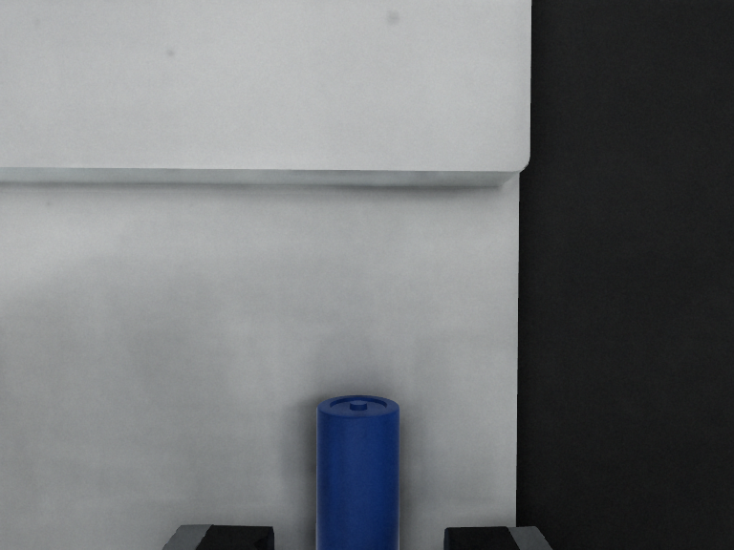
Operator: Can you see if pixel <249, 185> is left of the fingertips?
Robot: Yes.
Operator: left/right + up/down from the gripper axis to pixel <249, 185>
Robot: Move the gripper 21 millimeters left and 66 millimeters up.
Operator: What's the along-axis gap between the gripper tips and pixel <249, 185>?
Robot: Roughly 11 millimeters ahead of the tips.
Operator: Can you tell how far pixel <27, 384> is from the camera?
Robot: The depth is 95 millimeters.
